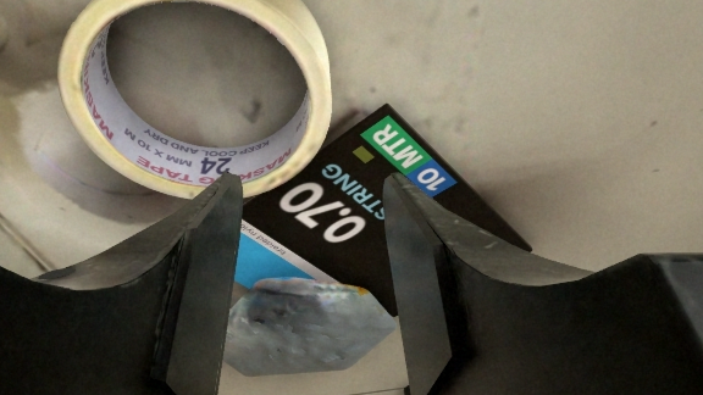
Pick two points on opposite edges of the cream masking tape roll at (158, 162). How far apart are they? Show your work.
Actual size ~ 8.9 cm
Edges: (57, 77), (329, 71)
Size in pixels = sqrt((329 - 57)**2 + (77 - 71)**2) = 272 px
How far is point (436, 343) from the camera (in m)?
0.09
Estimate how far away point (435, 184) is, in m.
0.22
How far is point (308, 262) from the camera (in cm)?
25.3
